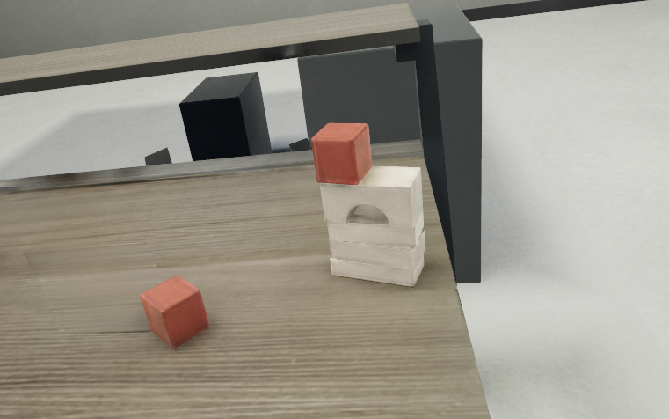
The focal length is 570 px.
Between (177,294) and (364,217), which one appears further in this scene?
(364,217)

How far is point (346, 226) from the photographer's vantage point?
1.249 ft

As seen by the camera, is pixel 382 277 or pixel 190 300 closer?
pixel 190 300

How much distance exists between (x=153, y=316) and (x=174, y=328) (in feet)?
0.056

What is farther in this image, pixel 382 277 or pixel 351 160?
pixel 382 277

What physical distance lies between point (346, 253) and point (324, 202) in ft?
0.137

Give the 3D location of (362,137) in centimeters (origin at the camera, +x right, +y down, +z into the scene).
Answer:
(1.8, -4.5, 35.7)

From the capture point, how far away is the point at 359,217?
0.383 meters

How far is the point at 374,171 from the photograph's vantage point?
0.374 m

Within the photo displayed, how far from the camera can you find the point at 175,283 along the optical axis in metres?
0.364

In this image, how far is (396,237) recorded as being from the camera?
0.372 meters

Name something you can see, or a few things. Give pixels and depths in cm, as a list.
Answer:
- wooden arch block (392,189): 35.2 cm
- pale wooden block (410,277): 38.1 cm

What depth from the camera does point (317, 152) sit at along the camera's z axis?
35.6 cm

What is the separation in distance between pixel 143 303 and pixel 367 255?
15.0 centimetres

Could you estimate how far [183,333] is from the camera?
354 millimetres

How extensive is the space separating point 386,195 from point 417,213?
1.07 inches

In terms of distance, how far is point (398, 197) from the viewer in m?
0.353

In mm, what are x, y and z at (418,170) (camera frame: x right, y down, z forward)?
(54, -25, 368)
